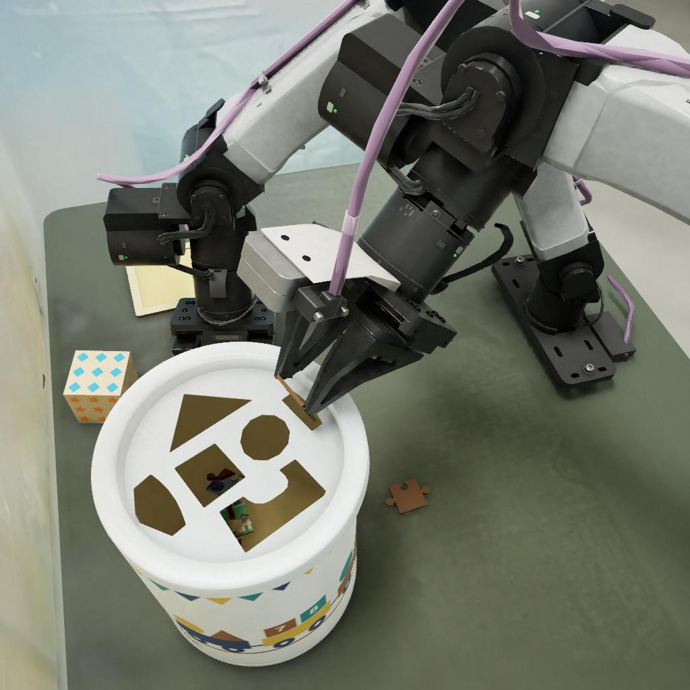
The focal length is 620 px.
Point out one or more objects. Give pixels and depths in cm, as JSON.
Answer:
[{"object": "white shape sorter", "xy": [250, 369], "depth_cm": 46.5}]

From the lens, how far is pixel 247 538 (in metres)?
0.589

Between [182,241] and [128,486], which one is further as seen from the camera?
[182,241]

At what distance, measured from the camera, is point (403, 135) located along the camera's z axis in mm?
369

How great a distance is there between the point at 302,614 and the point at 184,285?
46.5cm

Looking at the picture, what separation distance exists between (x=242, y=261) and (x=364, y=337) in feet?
0.268

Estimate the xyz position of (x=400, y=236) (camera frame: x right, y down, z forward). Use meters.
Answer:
(0.032, -0.064, 0.363)

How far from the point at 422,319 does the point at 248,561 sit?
0.175 metres

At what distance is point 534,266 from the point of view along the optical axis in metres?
0.799

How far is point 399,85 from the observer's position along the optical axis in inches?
9.35

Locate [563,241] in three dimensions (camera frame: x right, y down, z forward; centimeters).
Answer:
(21.4, -10.1, 60.8)

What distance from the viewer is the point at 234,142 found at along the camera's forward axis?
0.489 meters

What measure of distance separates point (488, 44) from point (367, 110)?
0.317 ft

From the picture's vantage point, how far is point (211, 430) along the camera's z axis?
43.2 centimetres

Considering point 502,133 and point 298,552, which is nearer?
point 502,133

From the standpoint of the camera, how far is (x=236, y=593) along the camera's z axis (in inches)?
14.49

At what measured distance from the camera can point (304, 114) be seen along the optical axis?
1.587ft

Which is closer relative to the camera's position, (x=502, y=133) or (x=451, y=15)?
(x=451, y=15)
